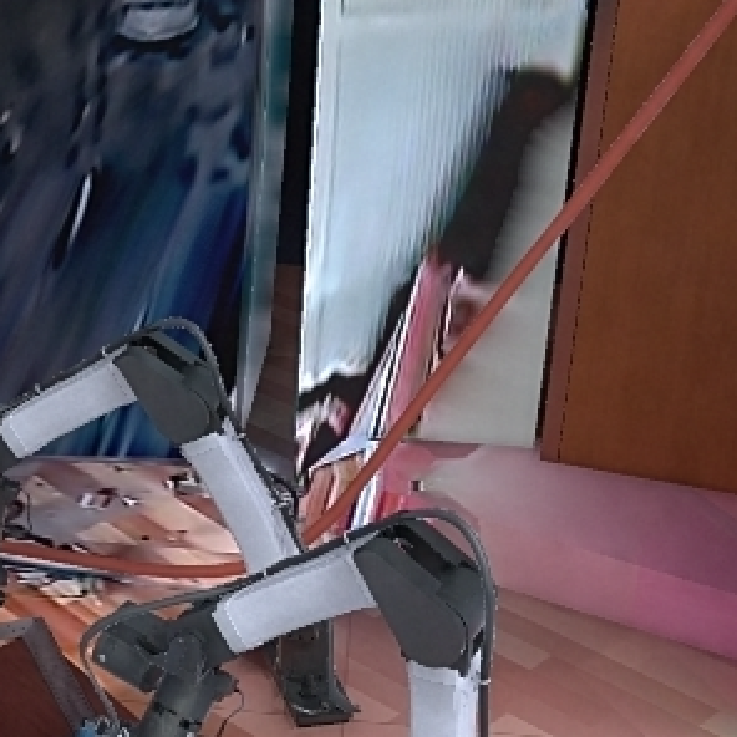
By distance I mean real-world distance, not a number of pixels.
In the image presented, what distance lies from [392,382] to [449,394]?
3.27 inches

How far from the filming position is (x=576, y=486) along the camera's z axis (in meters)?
2.537

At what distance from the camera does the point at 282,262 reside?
3.512 metres

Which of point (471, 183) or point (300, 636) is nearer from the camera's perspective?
point (300, 636)

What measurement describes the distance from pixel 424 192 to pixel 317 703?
73.8cm

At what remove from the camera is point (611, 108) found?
2396 mm

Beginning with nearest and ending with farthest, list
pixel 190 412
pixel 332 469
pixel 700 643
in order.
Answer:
pixel 190 412 < pixel 700 643 < pixel 332 469

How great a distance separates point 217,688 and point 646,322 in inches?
38.17

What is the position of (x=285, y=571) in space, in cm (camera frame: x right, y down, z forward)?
(-7.6, 18.6, 167.6)

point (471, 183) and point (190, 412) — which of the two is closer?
point (190, 412)

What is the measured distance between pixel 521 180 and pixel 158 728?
1.032 metres

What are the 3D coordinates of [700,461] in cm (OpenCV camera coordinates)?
(45.3, 12.9, 254.6)

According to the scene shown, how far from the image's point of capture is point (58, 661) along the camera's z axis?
2.185m

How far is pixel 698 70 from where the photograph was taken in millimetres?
2351

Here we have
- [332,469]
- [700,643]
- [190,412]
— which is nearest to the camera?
[190,412]

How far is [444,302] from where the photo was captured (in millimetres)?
2555

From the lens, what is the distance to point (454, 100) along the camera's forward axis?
2.442 m

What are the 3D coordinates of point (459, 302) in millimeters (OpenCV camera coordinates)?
(125, -91, 2555)

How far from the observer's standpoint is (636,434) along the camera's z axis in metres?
2.555

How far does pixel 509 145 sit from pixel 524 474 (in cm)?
45.3

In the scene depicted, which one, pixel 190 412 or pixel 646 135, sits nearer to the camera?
pixel 190 412

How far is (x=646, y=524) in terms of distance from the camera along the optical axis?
2.451m

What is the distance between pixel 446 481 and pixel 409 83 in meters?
0.539
